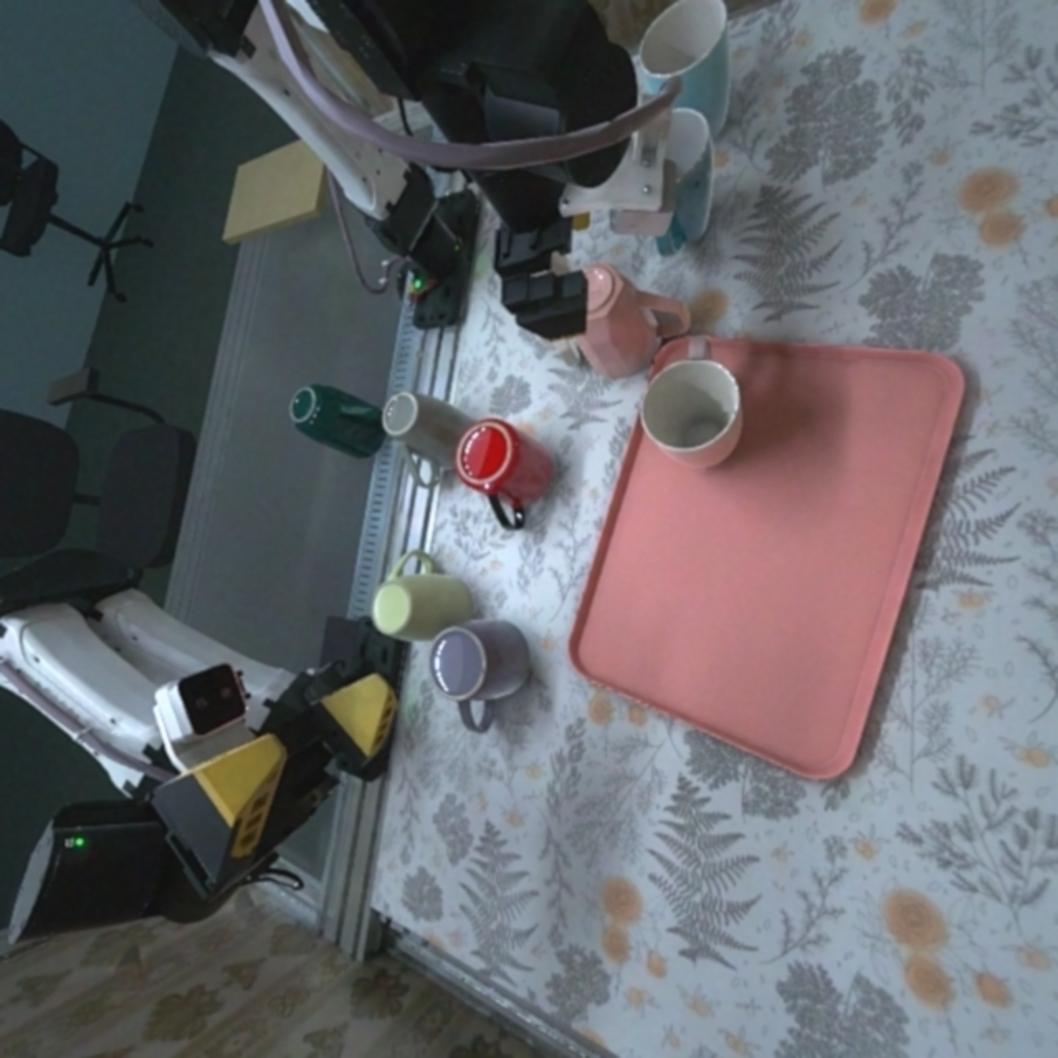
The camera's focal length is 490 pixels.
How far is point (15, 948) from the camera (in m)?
0.546
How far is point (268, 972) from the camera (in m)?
0.574
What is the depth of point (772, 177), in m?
0.518
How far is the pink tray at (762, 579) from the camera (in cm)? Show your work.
Real size ~ 38.6 cm
Edges: (701, 730), (819, 344)
Size in pixels = sqrt((819 - 701)**2 + (730 - 344)**2) = 404 px
Depth = focal length * real size / size in pixels = 490 * 38.6 / 404 = 46.8 cm
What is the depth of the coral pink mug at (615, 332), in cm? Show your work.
Real size ~ 9.8 cm
Edges: (596, 370), (639, 289)
Size in pixels = sqrt((639 - 596)**2 + (370 - 289)**2) = 92 px
Depth = focal length * real size / size in pixels = 490 * 9.8 / 92 = 52.2 cm
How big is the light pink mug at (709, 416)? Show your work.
Real size ~ 9.0 cm
Edges: (662, 370), (735, 442)
Size in pixels = sqrt((735 - 662)**2 + (442 - 370)**2) = 103 px
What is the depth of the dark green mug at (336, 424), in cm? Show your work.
Real size ~ 7.7 cm
Edges: (327, 446), (350, 393)
Size in pixels = sqrt((350 - 327)**2 + (446 - 393)**2) = 58 px
Depth = focal length * real size / size in pixels = 490 * 7.7 / 58 = 65.1 cm
